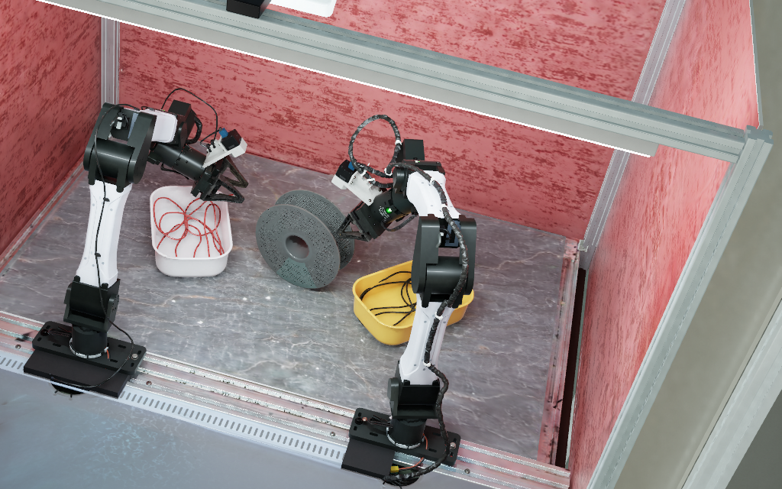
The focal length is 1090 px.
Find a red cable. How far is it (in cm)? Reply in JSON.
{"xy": [188, 215], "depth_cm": 237.2}
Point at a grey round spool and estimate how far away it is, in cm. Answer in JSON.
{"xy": [306, 215], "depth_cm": 216.5}
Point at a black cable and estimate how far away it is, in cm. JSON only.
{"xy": [389, 307], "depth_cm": 226.8}
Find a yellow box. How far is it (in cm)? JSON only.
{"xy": [386, 331], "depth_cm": 215.4}
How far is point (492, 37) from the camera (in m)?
2.327
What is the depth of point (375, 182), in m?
2.036
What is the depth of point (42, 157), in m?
2.361
